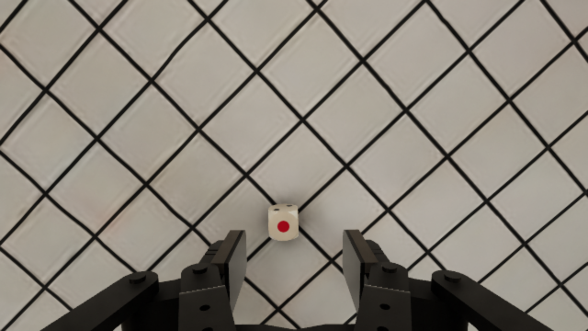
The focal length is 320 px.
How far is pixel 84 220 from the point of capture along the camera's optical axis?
7.63 inches

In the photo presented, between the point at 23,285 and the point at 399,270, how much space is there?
0.752 ft

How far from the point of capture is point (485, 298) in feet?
0.295

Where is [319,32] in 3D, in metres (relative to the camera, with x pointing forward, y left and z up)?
(0.177, -0.014, 0.074)

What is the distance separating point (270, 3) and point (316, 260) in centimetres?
15.3

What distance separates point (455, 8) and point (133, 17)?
0.178 metres

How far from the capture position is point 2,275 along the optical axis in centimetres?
19.8

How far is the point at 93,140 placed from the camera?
0.186 m

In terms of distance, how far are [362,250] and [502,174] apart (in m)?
0.123

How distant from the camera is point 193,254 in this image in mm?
198

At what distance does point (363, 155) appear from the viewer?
18.9 centimetres

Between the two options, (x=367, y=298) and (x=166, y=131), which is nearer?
(x=367, y=298)

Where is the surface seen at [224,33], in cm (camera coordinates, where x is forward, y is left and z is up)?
(17.6, 3.8, 7.3)

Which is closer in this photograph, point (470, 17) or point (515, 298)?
point (470, 17)

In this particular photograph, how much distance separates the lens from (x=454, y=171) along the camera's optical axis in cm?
19.1

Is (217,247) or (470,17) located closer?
(217,247)

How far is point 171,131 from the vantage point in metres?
0.186
